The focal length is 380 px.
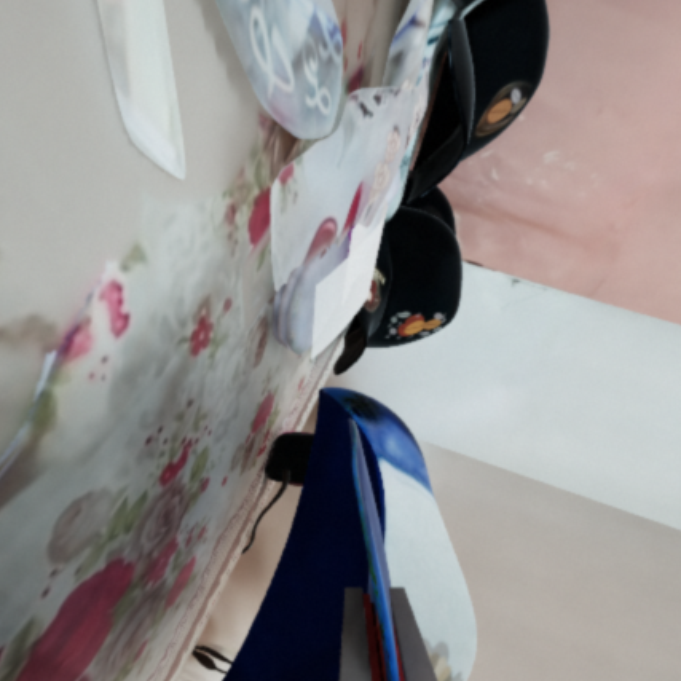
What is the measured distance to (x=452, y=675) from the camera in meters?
0.155

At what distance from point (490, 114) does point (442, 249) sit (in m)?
0.143

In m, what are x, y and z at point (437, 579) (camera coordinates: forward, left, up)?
(0.164, -0.045, -0.115)

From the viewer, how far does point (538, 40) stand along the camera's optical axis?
17.04 inches

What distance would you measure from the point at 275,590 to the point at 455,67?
47.4 cm

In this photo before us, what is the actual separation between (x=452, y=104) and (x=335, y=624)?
626 mm

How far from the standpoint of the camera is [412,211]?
1.701ft

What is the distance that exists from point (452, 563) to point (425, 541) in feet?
0.085

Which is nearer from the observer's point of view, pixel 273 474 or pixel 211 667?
pixel 273 474

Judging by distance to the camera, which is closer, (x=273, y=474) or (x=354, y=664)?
(x=354, y=664)

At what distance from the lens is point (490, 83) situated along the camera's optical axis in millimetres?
432

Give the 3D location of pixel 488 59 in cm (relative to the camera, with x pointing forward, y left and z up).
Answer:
(42.2, -14.3, 26.0)

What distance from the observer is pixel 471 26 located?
0.418 metres

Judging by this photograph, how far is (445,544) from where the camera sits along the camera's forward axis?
0.618 ft

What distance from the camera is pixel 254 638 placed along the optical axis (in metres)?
0.263

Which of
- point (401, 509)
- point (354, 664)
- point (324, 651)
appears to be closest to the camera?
point (354, 664)

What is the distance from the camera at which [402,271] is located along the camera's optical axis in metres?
0.485
